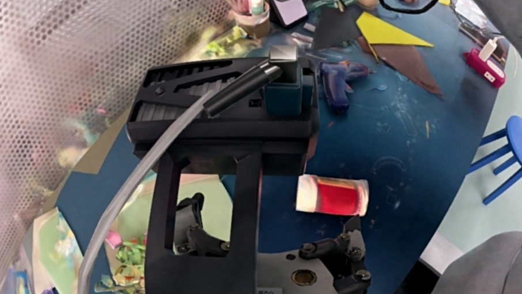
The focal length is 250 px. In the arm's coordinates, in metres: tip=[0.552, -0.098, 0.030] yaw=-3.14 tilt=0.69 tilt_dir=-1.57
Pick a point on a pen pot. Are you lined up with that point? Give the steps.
Pen pot: pixel (249, 28)
Spot straight below the gripper: (279, 232)
Offset right in the image ≈ -0.068 m
Offset up in the image ≈ 0.398 m
Image right, in the arm's axes = (cos(yaw), sin(yaw)) = (cos(-3.14), sin(-3.14)) = (-1.000, -0.002)
Image up, in the arm's axes = (-sin(yaw), cos(yaw)) = (0.002, -1.000)
Move = offset right * image right + offset up * image up = -0.068 * (-1.000, -0.002) + 0.398 * (0.002, -1.000) = (0.069, -0.398) m
New position = tip + move = (0.552, -0.098) + (0.069, -0.398) = (0.621, -0.496) m
Distance to move = sqrt(0.069^2 + (-0.398)^2) = 0.404 m
Lined up (within 0.02 m)? 0.404 >= 0.02, so no
